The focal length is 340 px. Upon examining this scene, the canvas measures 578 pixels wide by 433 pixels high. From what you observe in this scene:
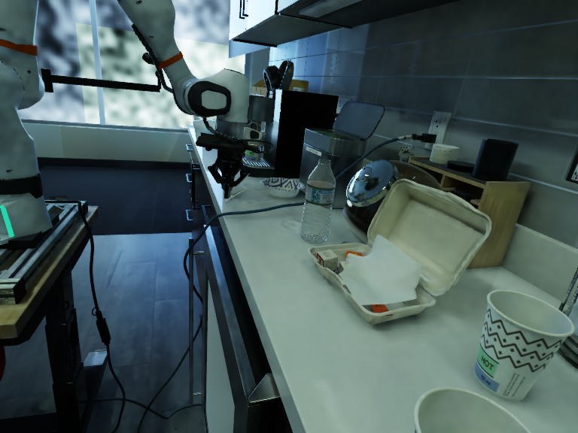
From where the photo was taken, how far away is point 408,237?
697 millimetres

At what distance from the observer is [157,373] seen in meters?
1.45

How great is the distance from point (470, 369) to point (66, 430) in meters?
1.17

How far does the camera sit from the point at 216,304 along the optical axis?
0.72 m

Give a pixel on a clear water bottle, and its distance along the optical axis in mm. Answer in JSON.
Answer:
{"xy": [321, 197], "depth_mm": 746}

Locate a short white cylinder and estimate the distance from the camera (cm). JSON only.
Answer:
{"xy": [442, 156], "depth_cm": 86.1}

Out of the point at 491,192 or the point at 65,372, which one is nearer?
the point at 491,192

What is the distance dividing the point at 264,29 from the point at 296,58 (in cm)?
30.6

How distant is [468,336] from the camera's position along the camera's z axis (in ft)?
1.75

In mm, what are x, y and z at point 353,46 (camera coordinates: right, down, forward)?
(274, -724, 1438)

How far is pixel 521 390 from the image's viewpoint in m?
0.41

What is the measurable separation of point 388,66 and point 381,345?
104.5 cm

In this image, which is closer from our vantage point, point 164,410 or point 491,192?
point 491,192

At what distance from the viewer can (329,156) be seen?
1001 millimetres

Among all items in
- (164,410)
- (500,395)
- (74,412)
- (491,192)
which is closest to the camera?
(500,395)

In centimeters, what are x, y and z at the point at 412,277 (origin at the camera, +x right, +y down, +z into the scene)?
(21.1, 10.5, 57.5)

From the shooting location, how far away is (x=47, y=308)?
77.5cm

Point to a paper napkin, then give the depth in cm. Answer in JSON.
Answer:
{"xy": [391, 264], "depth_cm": 60.8}

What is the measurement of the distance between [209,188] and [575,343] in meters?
1.03

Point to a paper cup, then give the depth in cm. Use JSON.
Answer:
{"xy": [536, 325], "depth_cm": 43.7}

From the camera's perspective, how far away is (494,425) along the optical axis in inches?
10.73
